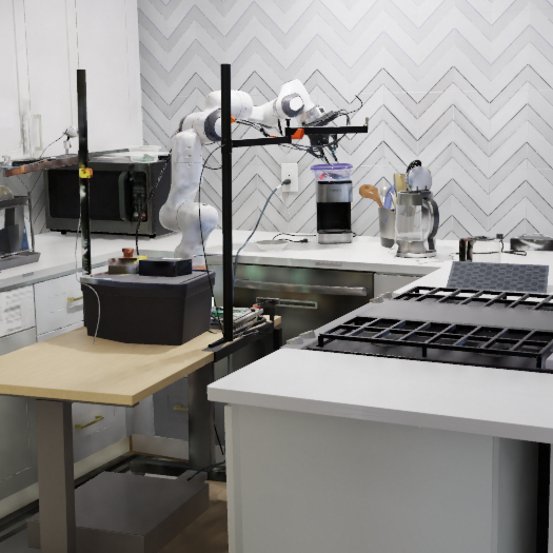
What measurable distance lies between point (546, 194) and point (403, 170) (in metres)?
0.59

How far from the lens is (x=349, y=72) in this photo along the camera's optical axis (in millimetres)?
4561

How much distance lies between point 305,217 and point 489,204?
2.675ft

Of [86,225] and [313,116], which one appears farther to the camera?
[313,116]

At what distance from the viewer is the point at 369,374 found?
2449 millimetres

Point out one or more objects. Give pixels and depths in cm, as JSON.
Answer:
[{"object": "black box", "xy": [156, 263], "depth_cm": 361.0}, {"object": "black stove grates", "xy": [420, 297], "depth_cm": 313.5}, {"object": "clear glass container", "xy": [415, 210], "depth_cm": 401.4}]

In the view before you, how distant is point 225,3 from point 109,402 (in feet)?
7.97

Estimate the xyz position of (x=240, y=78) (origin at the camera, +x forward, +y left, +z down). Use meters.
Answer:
(4.798, 0.157, -0.866)

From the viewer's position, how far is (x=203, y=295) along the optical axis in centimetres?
363.8

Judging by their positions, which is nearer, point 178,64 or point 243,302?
point 243,302

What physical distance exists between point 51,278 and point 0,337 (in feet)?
1.13

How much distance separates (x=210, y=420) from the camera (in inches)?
160.80

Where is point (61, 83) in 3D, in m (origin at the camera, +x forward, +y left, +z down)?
(4.517, 0.886, -0.795)

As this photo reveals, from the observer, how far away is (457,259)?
13.091 feet

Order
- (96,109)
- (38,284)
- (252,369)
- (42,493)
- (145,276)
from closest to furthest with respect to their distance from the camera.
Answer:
(252,369) < (42,493) < (145,276) < (38,284) < (96,109)

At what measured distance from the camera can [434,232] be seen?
3.98 meters

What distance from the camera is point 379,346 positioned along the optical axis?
106.57 inches

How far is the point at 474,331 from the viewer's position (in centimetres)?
269.3
